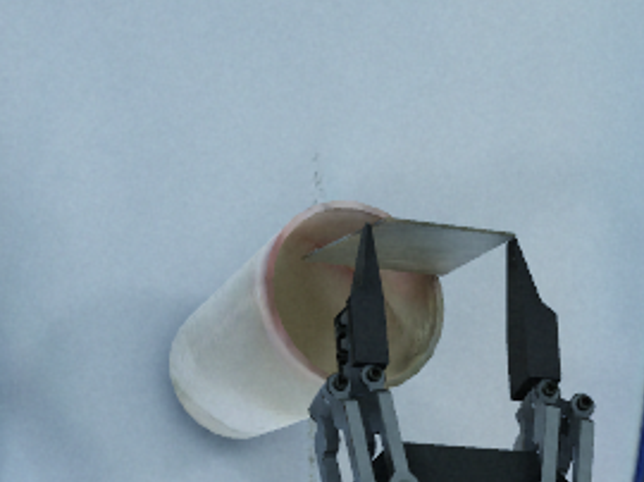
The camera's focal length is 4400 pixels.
Between pixel [511, 456] and pixel [626, 168], the one lying at greater depth is pixel [626, 168].
Pixel [223, 10] sits 1.82 metres from the camera.
The camera sees pixel [41, 351] at a depth of 1.76 metres.
Pixel [63, 354] sits 1.76 metres from the camera.
The Euclidean distance from pixel [63, 354] to pixel [511, 456] measures 0.28 metres.
Pixel [79, 130] and pixel [409, 3] sit about 0.16 metres from each other.
